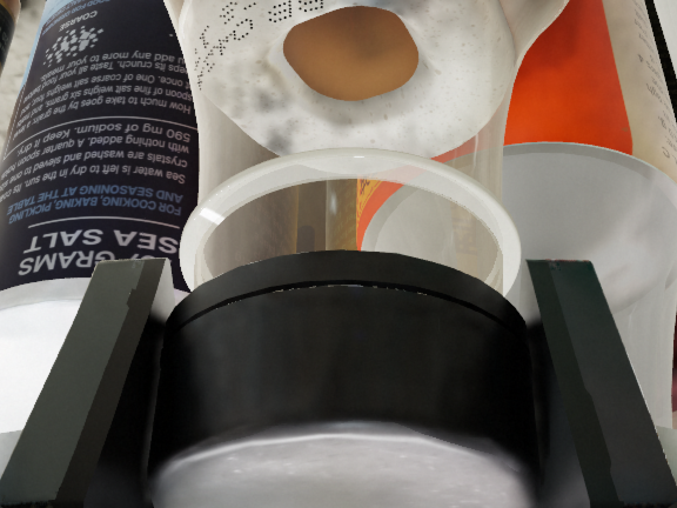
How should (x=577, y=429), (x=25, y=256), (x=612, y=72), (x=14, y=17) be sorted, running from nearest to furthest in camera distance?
(x=577, y=429)
(x=612, y=72)
(x=25, y=256)
(x=14, y=17)

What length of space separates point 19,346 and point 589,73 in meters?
0.138

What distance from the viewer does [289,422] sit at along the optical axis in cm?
7.9

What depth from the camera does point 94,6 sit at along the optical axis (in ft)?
0.879

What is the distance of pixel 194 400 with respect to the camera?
8.5cm

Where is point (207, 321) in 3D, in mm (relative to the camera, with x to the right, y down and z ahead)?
(-12, 6, 88)

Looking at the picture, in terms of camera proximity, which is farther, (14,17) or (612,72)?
(14,17)

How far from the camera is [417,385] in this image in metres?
0.081

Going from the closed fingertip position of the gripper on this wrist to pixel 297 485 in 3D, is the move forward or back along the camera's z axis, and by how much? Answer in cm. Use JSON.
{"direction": "back", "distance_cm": 2.1}

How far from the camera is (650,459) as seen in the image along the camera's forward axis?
0.073 m

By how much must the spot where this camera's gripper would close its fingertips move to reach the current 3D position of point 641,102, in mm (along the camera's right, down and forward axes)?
(58, -38, 76)

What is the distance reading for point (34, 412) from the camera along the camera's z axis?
8.0cm

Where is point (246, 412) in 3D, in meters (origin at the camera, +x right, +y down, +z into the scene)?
(-0.008, 0.013, 0.080)

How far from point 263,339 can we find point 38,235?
5.83 inches

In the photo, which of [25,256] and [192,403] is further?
[25,256]

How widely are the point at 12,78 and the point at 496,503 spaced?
0.295m

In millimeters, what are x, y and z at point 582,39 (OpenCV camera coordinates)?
(48, -42, 187)

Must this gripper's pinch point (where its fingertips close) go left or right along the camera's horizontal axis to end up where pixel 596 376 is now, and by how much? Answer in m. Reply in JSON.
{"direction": "right", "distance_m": 0.021}

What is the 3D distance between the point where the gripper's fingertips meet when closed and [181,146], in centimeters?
13.9

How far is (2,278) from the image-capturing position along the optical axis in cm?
21.5

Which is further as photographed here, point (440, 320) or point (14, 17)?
point (14, 17)

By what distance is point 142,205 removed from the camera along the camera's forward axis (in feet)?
0.727

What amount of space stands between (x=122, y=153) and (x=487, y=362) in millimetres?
162

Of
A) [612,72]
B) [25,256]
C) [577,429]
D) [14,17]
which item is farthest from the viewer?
[14,17]

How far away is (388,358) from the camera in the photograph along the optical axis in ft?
0.268
